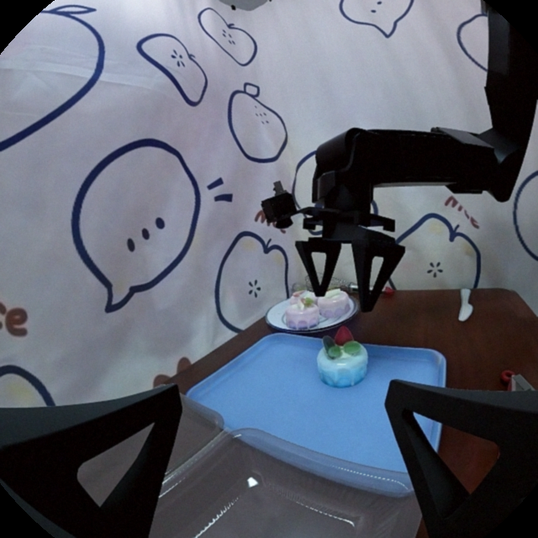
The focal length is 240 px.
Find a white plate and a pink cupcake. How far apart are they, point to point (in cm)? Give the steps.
White plate: at (276, 322), depth ≈ 48.5 cm
Pink cupcake: at (307, 320), depth ≈ 42.9 cm
Difference across the image ≈ 5.6 cm
Depth difference = 48.5 − 42.9 = 5.6 cm
Straight-line distance = √(difference across the image² + depth difference²) = √(5.6² + 5.6²) = 7.9 cm
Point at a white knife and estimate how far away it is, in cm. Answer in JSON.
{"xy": [465, 292], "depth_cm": 41.2}
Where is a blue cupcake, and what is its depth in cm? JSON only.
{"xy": [343, 361], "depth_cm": 26.3}
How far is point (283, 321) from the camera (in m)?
0.494
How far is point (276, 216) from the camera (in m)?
0.216
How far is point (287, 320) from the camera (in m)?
0.451
